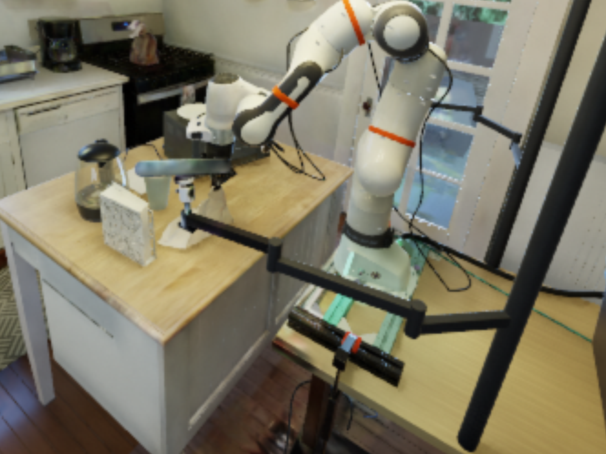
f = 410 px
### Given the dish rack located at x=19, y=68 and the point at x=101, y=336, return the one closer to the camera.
the point at x=101, y=336

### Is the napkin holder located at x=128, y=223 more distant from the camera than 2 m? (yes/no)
no

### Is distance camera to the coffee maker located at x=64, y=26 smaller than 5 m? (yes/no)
yes

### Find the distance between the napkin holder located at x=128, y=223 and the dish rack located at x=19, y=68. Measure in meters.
1.71 m

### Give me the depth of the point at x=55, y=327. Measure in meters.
1.34 m

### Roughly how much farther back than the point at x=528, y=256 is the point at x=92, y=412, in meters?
1.10 m

